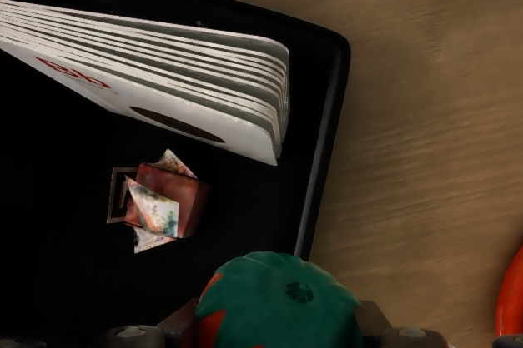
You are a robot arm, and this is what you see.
**Question:** What's the approach distance from the fingertips to the white board book located at column 197, row 68? Reply in plain English.
**Answer:** That'd be 0.3 in.

**Question:** Hey, is the hand aimed at the white board book located at column 197, row 68 to within about 1.7 in?
**Answer:** no

**Question:** Can you confirm the small reddish-brown cube located at column 155, row 202 lies to the right of the end effector?
**Answer:** no

